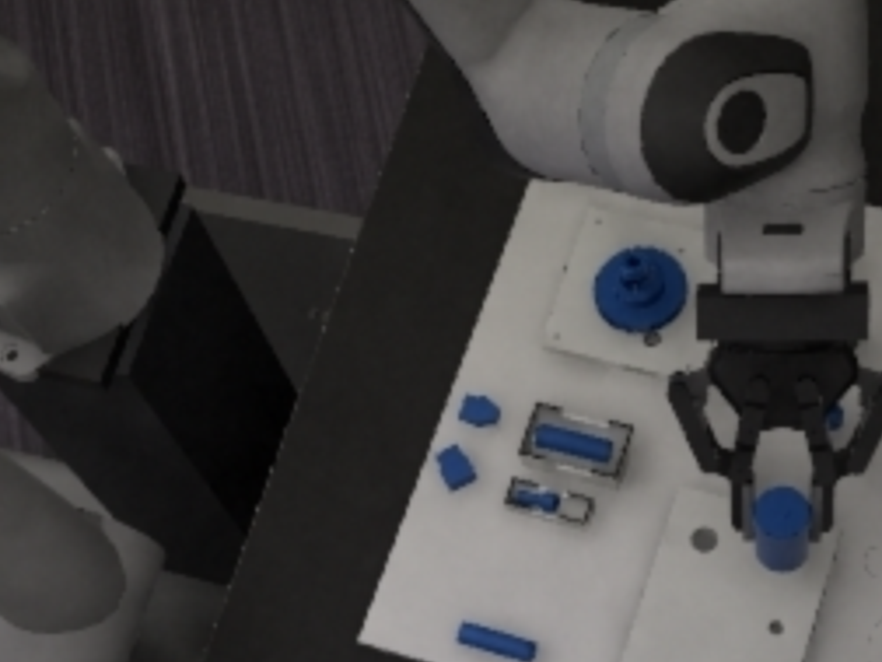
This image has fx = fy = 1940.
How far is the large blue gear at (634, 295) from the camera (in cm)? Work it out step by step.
Physical size ≈ 6.4 cm
Endpoints: (609, 322), (675, 255)
Size in the image = √((675 − 609)² + (322 − 255)²) = 94 px
Distance = focal length × physical size ÷ size in the image = 1940 × 6.4 ÷ 94 = 132.1 cm
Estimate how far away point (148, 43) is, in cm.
241.1
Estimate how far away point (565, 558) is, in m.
1.242
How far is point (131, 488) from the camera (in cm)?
163.0
